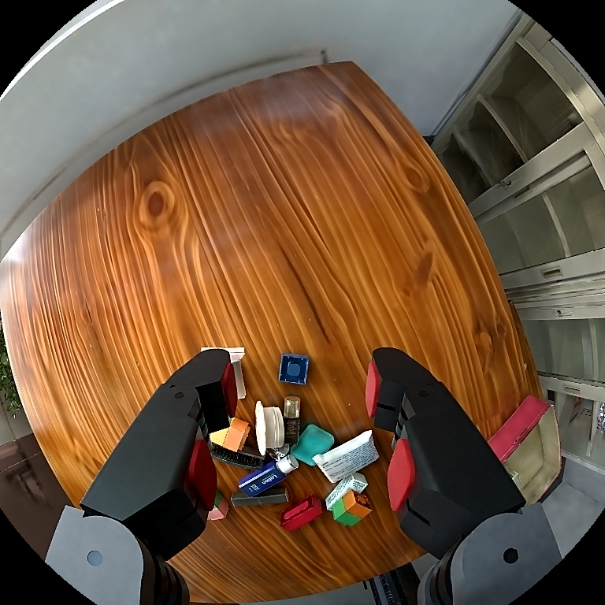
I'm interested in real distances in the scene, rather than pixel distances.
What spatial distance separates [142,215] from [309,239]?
26.0cm

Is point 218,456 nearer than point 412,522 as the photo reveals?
No

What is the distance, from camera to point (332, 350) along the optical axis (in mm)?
310

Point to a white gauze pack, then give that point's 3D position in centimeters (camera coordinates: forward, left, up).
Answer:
(341, 468), at (27.3, -5.0, -21.3)

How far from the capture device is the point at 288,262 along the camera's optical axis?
31.6cm

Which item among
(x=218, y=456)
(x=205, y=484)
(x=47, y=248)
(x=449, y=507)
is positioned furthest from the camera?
(x=47, y=248)

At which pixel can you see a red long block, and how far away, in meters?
(311, 505), 0.279 meters

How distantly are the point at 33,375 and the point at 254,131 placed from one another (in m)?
0.642

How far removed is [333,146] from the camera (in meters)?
0.329

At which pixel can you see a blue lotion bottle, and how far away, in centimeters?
(252, 484), 27.3 centimeters

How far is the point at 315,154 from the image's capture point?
327 mm

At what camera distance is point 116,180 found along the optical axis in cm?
31.9

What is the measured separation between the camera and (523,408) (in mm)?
298

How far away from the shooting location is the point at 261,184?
0.322 meters

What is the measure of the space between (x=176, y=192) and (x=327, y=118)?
26.6 cm

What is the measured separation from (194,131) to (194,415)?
426 mm

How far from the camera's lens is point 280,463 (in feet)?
0.926

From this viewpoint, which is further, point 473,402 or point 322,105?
point 322,105

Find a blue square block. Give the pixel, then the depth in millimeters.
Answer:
(290, 366), 284 millimeters

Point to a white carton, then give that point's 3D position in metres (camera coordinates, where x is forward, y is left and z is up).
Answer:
(359,482), at (0.274, -0.077, -0.243)

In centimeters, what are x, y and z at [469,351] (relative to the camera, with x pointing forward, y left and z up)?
(31.4, -24.8, -7.3)

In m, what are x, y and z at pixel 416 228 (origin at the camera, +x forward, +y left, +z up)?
(0.324, -0.162, 0.106)

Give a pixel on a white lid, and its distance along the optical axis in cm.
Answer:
(272,428), 25.3 cm
